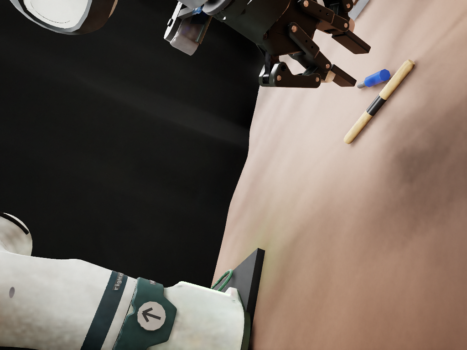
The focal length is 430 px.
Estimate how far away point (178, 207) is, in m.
0.889
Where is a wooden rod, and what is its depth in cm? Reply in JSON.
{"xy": [371, 110], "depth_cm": 45.4}
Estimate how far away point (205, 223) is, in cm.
89.1
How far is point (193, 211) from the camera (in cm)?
89.8
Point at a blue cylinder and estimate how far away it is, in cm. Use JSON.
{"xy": [372, 78], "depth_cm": 47.0}
